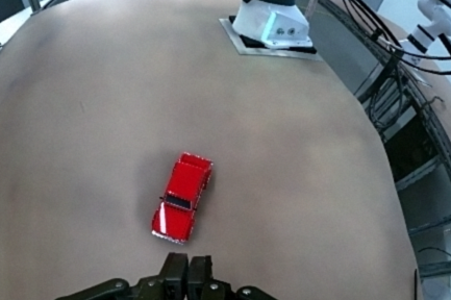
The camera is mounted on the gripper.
TCP vertical move in camera frame for the red toy car at <177, 214>: up
tool tip to the point at <157, 125> (m): 0.225
offset to the point at <41, 188>, gripper frame (m; use signs: + is right and up and forward): [-0.249, +0.053, +0.099]
the red toy car at <177, 214> horizontal side vs hand: left
